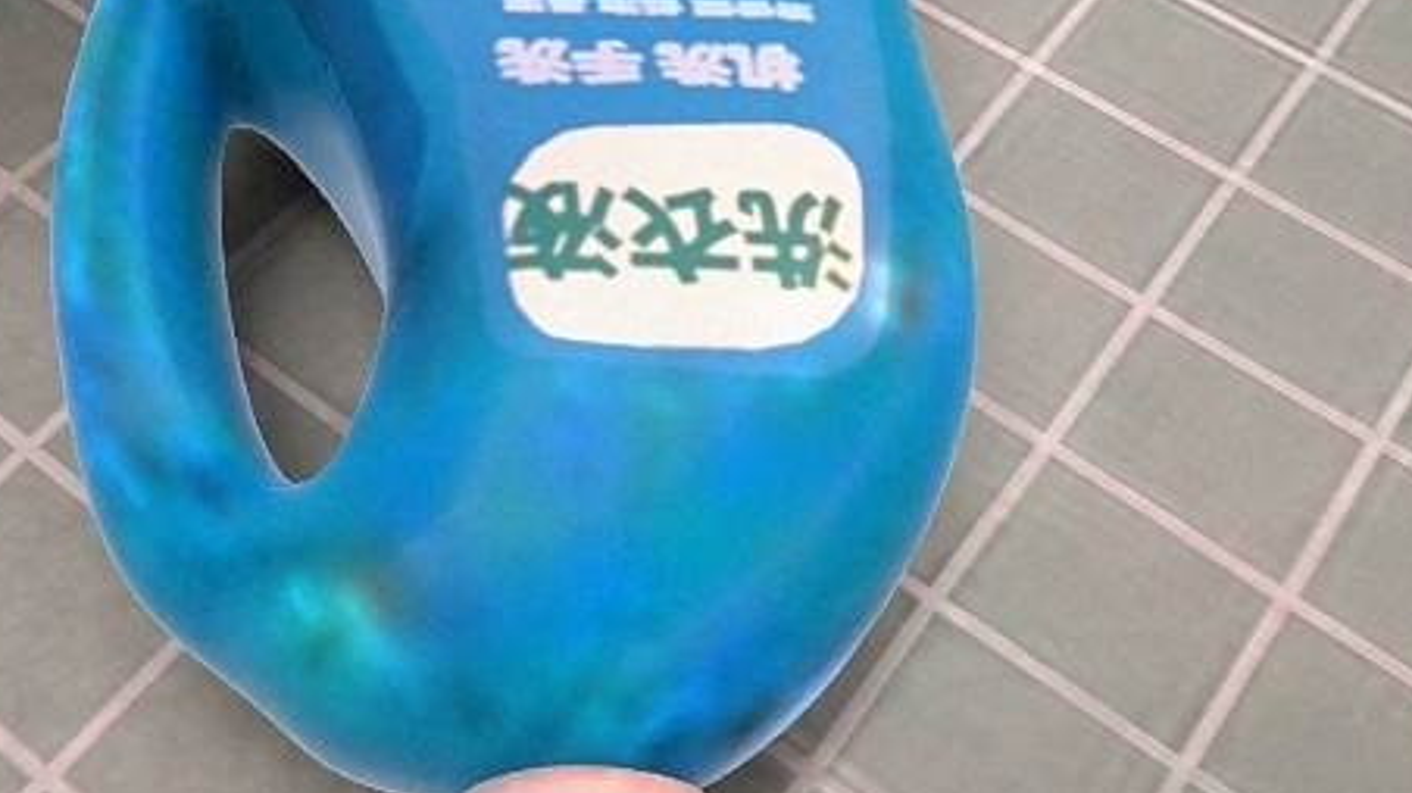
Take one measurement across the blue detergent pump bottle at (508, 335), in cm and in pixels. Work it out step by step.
Physical size ≈ 12.0 cm
Edges: (57, 335), (976, 335)
Size in the image = 976 - 57 = 919 px
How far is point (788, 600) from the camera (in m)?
0.14
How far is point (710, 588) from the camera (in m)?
0.14
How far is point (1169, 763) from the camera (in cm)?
19.8
